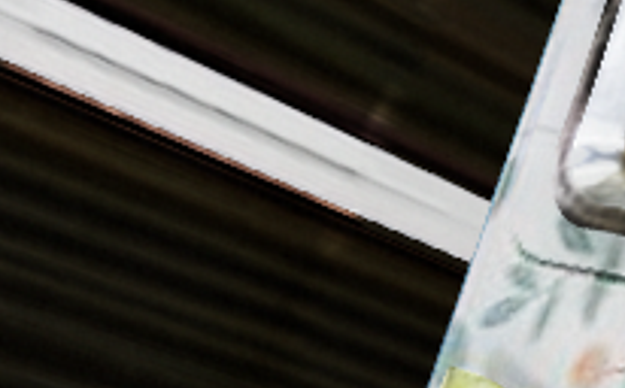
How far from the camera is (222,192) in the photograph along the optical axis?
1117 millimetres

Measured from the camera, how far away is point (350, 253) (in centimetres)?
117.3

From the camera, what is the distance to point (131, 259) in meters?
1.115

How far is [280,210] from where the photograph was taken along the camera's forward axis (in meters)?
1.139

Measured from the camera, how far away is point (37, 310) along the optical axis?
1.107 m

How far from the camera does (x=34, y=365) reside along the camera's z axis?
3.682 feet

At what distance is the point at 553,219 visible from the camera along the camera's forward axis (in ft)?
2.296

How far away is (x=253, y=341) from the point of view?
1.176 meters

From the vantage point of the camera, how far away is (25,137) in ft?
3.460
